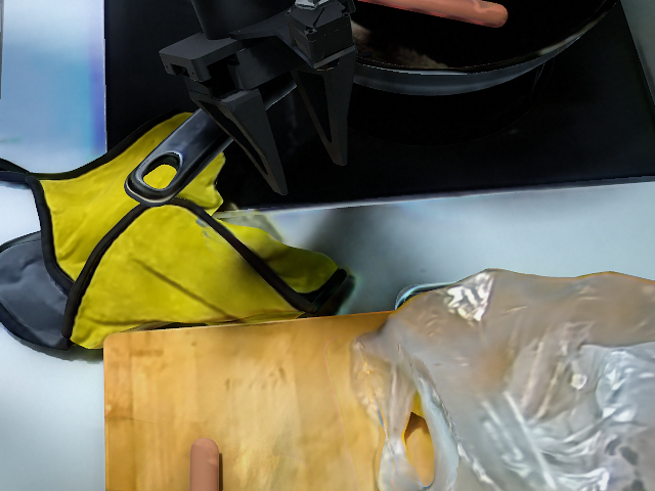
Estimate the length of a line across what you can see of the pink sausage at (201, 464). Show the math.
True span ≈ 1.8 cm
Edge pixels: (190, 464), (218, 464)
Span in pixels = 218 − 190 = 28 px
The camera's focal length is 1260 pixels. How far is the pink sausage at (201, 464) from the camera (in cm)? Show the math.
Distance = focal length × true span ÷ span in pixels = 1260 × 1.8 ÷ 28 = 81.0 cm
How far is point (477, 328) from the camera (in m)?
0.825
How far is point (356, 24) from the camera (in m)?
1.002
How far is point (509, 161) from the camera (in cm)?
99.1
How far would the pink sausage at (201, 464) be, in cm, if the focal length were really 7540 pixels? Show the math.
Distance = focal length × true span ÷ span in pixels = 7540 × 1.8 ÷ 28 = 484.7 cm
